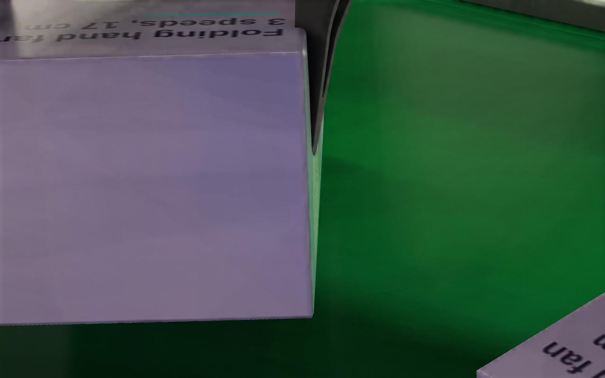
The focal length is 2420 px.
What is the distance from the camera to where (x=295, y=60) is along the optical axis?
1.806ft

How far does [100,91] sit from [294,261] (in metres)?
0.06

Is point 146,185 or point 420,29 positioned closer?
point 146,185

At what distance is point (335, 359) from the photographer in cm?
66.6

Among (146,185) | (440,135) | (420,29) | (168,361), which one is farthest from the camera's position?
(420,29)

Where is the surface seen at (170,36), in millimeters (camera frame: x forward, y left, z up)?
(566, 31, 36)

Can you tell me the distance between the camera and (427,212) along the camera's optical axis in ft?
2.38

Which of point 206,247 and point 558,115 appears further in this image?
point 558,115

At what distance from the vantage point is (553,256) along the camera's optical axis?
2.309 ft

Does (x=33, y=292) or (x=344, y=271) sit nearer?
(x=33, y=292)

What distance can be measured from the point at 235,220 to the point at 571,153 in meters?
0.21

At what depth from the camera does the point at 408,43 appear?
2.671 feet

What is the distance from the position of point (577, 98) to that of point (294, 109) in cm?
24.2

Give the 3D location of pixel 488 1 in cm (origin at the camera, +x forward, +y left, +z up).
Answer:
(83.2, -6.4, 6.5)

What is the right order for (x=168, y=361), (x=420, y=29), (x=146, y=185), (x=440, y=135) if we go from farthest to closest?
(x=420, y=29) → (x=440, y=135) → (x=168, y=361) → (x=146, y=185)

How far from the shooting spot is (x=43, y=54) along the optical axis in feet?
1.82

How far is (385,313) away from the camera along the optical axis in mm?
683

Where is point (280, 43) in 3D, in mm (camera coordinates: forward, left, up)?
(556, 5, 33)

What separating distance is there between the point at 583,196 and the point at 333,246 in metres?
0.08

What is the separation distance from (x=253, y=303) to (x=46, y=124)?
64 mm

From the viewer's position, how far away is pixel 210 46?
55.6 centimetres

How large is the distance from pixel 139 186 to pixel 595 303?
11.0 cm

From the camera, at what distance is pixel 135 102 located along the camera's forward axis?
0.55 m
